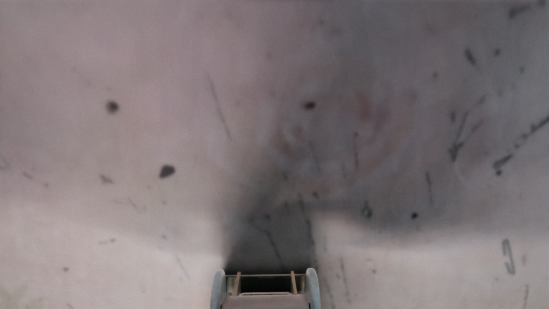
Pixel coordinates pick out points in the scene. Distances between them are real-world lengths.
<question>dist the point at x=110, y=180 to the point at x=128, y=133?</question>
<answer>Approximately 0.014 metres.</answer>
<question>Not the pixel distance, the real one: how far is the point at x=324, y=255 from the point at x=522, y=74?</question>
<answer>That's roughly 0.072 metres.</answer>
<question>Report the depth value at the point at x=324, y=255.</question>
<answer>About 0.119 metres.</answer>
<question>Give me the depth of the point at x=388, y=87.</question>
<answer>About 0.105 metres from the camera.</answer>
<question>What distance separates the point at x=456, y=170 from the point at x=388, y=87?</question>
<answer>Just about 0.031 metres.</answer>
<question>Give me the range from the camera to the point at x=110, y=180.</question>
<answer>Roughly 0.111 metres.</answer>
